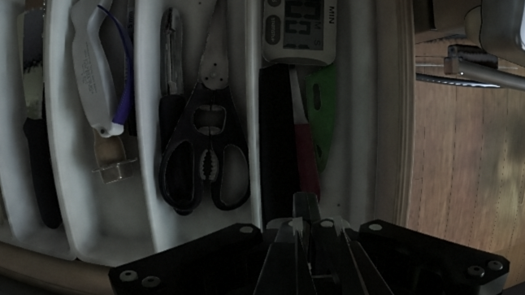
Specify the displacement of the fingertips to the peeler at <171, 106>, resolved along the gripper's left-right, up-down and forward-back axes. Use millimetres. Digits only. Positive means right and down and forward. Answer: (-110, -47, +101)
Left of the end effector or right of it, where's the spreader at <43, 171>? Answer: left
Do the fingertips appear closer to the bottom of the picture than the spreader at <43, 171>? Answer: yes
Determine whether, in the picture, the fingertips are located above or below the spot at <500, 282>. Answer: above
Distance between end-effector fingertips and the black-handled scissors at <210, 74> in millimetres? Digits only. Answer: 150
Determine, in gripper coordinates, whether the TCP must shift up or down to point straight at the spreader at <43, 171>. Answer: down
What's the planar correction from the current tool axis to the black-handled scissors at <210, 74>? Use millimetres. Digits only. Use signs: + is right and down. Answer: (-75, -74)
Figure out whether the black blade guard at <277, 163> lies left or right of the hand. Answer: left
